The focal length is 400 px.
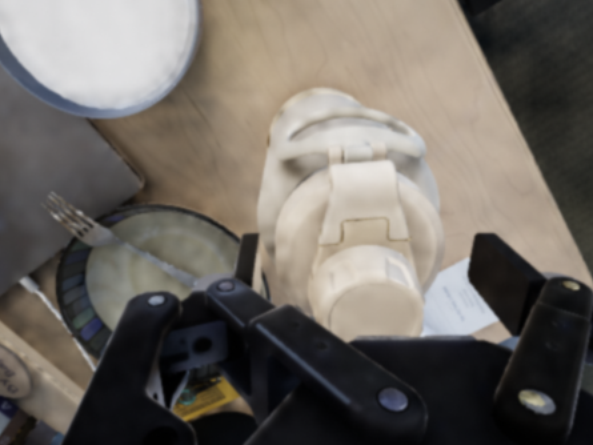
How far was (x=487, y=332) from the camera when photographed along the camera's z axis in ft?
1.550

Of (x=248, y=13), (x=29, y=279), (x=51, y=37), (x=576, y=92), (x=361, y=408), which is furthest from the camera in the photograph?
(x=576, y=92)

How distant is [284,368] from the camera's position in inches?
3.84

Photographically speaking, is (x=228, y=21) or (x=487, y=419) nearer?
(x=487, y=419)

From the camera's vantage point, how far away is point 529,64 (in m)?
1.077

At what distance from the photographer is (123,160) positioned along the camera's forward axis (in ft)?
1.203

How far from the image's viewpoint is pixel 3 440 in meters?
0.449

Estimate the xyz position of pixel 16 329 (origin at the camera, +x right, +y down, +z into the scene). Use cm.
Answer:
(-32.4, 12.4, 45.8)

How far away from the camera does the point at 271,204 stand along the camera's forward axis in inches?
7.31

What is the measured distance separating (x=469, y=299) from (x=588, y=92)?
992 millimetres

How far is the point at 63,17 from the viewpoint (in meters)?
0.273

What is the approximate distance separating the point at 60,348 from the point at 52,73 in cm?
33.2

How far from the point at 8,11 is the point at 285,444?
1.094 feet

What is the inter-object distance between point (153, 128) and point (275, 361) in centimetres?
32.8

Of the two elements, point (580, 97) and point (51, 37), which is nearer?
point (51, 37)

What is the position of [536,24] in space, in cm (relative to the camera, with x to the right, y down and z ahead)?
(61.1, -50.5, 103.9)

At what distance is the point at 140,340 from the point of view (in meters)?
0.092
